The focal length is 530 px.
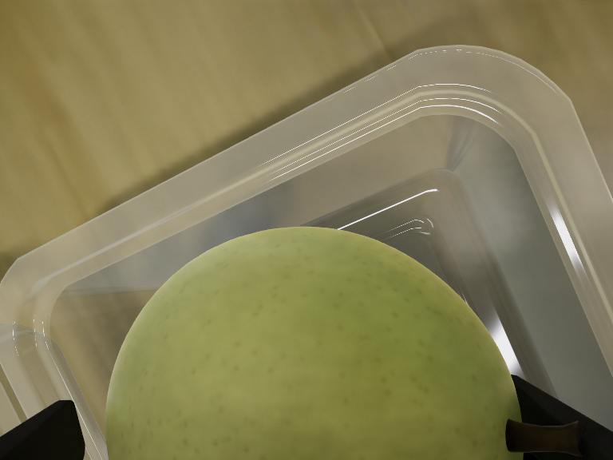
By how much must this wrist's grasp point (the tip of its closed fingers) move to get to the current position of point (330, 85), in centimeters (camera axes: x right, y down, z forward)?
(1.0, -7.5, 2.6)

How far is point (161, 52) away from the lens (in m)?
0.15

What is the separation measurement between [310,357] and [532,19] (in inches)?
3.75

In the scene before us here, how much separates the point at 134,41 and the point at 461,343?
0.12 meters

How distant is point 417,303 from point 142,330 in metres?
0.05

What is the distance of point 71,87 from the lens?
0.15 m

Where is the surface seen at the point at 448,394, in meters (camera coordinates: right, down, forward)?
(0.021, 0.024, 0.076)

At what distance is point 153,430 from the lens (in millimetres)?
81

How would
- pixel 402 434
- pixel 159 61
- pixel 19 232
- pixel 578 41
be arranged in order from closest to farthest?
1. pixel 402 434
2. pixel 578 41
3. pixel 159 61
4. pixel 19 232

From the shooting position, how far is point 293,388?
0.242ft

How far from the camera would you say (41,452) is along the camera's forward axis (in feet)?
0.30

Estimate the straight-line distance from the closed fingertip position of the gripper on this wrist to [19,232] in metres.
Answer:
0.11

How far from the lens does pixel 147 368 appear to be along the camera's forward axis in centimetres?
8.6

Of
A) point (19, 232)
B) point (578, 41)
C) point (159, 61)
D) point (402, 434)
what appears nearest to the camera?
point (402, 434)

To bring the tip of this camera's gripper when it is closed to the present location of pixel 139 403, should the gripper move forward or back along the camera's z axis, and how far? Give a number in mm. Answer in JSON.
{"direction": "back", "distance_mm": 25}

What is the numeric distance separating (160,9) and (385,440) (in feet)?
0.41

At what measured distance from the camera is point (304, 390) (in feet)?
0.24

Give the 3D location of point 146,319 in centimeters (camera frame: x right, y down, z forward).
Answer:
(-2.9, 1.6, 9.6)

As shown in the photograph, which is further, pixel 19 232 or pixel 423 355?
pixel 19 232

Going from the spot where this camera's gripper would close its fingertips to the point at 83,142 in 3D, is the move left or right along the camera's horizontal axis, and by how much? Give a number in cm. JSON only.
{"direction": "left", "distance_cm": 6.3}

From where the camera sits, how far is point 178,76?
14.6 centimetres

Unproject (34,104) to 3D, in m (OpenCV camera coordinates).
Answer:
(-0.082, -0.038, 0.159)

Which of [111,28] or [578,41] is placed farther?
[111,28]

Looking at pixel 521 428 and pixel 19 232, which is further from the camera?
pixel 19 232

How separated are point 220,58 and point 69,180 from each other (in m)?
0.06

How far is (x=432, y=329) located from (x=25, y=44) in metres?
0.15

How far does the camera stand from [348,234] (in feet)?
0.33
